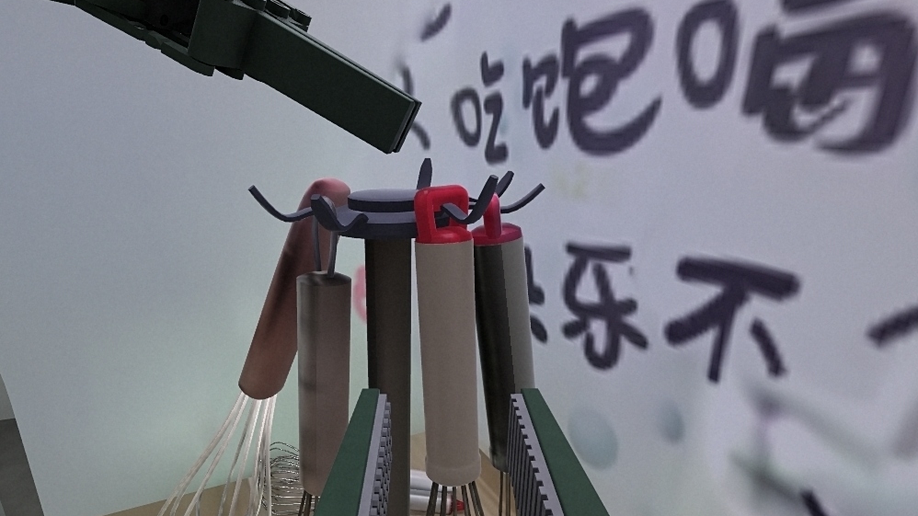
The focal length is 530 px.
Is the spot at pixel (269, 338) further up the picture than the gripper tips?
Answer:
Yep.
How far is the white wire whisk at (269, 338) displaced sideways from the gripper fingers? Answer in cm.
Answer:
7.2 centimetres left or so.
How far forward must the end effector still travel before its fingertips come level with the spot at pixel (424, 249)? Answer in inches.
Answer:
I'd say 2.2 inches.
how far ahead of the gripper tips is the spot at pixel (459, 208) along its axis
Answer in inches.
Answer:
Around 2.7 inches forward.
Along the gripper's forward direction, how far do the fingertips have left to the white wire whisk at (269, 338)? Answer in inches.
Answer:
3.2 inches or so.
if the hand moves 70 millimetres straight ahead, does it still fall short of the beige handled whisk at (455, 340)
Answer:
nope
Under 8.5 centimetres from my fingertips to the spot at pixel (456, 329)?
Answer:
yep
